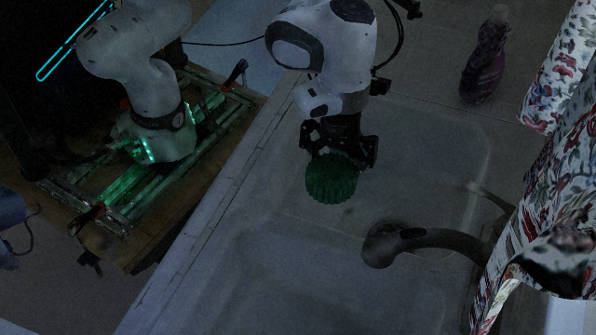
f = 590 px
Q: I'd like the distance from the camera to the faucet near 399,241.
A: The faucet near 399,241 is at a depth of 86 centimetres.
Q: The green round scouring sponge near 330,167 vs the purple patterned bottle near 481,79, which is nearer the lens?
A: The green round scouring sponge near 330,167 and the purple patterned bottle near 481,79 differ in depth, and the closer of them is the green round scouring sponge.
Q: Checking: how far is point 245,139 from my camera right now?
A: The image puts point 245,139 at a depth of 129 centimetres.
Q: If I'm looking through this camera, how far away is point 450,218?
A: By my estimate, point 450,218 is 137 centimetres from the camera.
